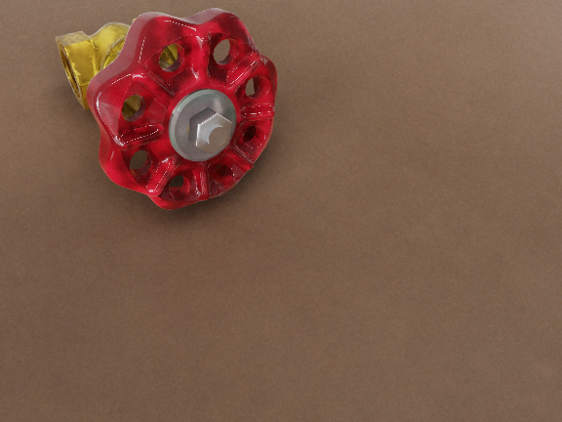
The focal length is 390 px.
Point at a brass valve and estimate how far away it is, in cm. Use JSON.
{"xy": [165, 91], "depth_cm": 8.9}
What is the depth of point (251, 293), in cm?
10.6
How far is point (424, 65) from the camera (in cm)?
17.0
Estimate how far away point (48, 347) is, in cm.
9.5
